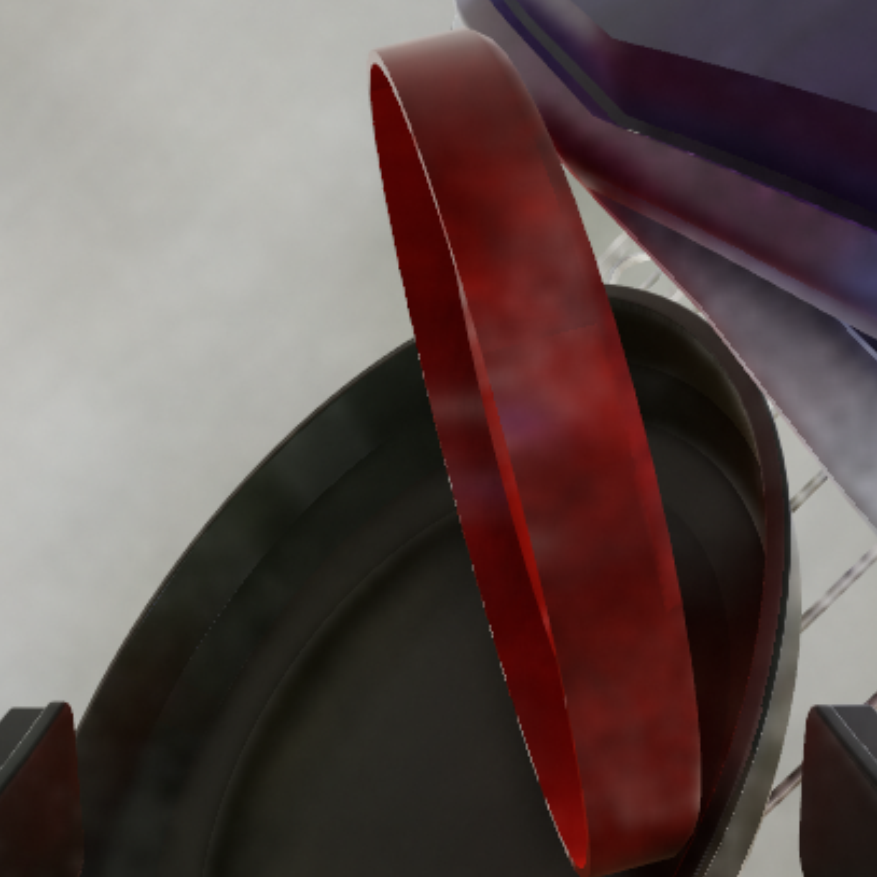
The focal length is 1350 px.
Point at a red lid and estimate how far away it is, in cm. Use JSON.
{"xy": [475, 175], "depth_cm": 19.5}
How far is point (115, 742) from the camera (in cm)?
42.3
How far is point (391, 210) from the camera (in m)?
0.309
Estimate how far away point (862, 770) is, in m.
0.137
